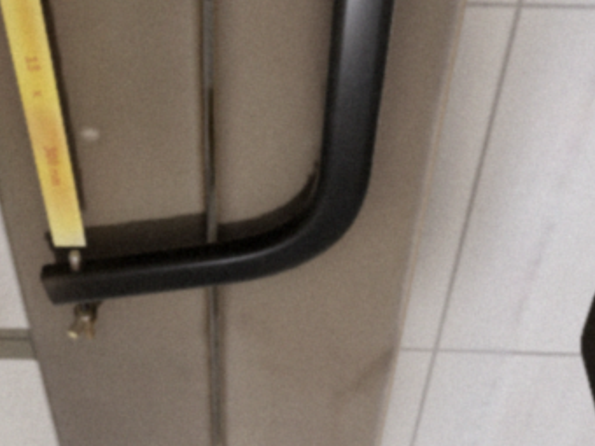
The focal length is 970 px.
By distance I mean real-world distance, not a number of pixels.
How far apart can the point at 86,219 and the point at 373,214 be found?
13.0cm

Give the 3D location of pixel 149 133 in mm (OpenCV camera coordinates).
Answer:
(-62, -37, 401)

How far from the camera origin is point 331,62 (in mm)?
351

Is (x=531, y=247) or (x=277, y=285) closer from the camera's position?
(x=277, y=285)

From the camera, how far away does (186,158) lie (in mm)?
411

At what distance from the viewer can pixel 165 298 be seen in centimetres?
47.9

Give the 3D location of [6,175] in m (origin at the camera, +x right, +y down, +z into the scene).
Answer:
(-0.128, -0.021, 0.417)

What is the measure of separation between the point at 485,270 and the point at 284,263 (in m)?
0.717

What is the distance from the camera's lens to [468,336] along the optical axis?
3.938 ft

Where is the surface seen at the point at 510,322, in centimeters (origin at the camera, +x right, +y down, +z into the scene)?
(25.5, 12.0, 118.1)

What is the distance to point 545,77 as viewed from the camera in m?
0.914

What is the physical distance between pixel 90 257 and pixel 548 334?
2.798 feet

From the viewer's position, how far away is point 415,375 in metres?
1.258

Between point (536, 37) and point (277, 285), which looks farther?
point (536, 37)

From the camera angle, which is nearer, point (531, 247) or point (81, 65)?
point (81, 65)

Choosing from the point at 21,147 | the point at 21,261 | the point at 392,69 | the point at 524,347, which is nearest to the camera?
the point at 392,69

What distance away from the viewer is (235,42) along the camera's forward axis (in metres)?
0.362

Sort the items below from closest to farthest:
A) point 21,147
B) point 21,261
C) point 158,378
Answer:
point 21,147 < point 21,261 < point 158,378

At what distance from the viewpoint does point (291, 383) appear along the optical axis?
523mm

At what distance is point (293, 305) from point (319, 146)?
10.4cm

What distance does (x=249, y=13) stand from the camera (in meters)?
0.353

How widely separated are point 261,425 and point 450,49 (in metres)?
0.272

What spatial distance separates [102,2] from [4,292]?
84.3 centimetres
